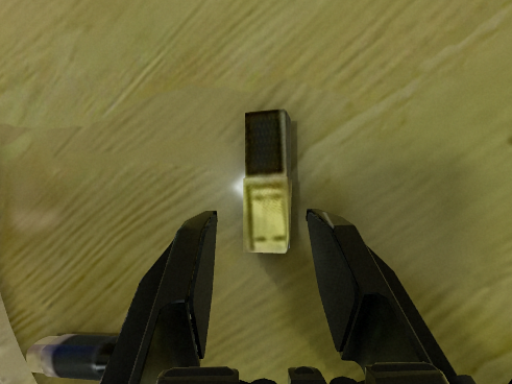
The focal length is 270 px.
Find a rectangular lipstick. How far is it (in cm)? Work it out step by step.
Location: (271, 153)
Edge pixels: (267, 109), (267, 168)
Apparent size = 168 - 109 = 59 px
Physical size ≈ 2.8 cm
Depth = focal length * physical size / apparent size = 270 * 2.8 / 59 = 12.8 cm
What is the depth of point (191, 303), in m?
0.06
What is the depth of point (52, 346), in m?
0.16
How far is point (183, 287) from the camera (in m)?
0.06
